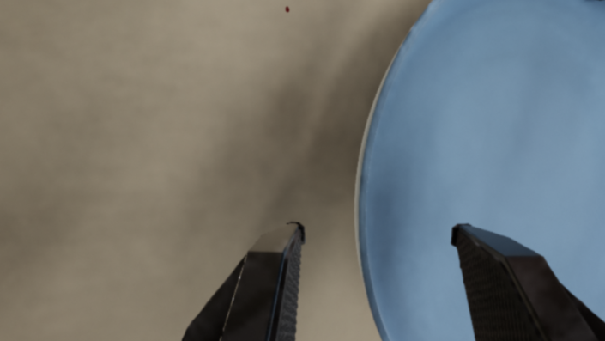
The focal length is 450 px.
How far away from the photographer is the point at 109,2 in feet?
0.54

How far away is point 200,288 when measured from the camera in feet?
0.68

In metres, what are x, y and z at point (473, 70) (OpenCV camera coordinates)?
(0.069, -0.040, 0.179)

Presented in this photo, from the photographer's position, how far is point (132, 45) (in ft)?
0.57

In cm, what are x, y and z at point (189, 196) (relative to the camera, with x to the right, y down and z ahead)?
(-5.0, 1.1, 19.6)

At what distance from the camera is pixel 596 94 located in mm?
212

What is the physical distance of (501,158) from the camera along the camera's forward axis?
18.9 cm

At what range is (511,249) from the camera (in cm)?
8.0

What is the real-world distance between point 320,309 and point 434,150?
0.419 ft

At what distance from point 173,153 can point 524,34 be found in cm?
15.7

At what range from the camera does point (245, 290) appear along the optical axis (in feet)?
0.23

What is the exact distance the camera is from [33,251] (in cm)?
16.1

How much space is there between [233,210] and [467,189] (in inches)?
4.12

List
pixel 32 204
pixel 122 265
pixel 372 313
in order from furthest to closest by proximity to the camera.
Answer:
pixel 122 265
pixel 32 204
pixel 372 313

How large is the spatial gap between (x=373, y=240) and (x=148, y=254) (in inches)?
3.75

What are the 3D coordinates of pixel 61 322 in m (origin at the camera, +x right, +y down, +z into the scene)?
(-0.092, 0.058, 0.171)

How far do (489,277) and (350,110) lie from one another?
177 millimetres

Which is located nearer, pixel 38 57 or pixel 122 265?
pixel 38 57

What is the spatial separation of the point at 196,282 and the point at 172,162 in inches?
2.23

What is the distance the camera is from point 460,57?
0.575 ft

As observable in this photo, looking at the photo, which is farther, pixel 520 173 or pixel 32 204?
pixel 520 173

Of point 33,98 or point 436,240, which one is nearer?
point 33,98

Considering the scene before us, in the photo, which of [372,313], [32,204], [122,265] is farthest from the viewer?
[122,265]
